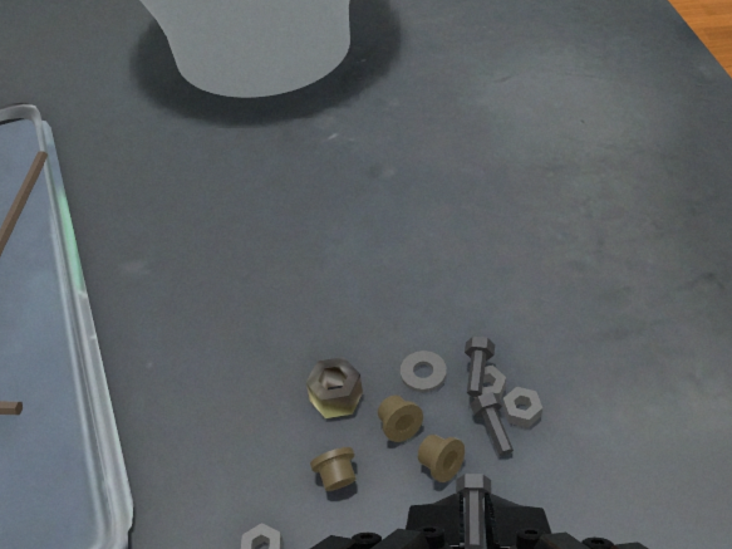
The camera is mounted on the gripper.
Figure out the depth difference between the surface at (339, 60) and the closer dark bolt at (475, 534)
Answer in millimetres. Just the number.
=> 188
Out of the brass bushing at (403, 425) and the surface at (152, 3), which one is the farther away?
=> surface at (152, 3)
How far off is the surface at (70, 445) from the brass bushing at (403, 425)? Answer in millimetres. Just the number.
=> 109
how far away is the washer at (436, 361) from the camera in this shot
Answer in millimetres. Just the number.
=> 277
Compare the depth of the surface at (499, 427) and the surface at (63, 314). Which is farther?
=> surface at (63, 314)
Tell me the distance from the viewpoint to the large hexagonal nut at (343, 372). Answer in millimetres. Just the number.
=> 268
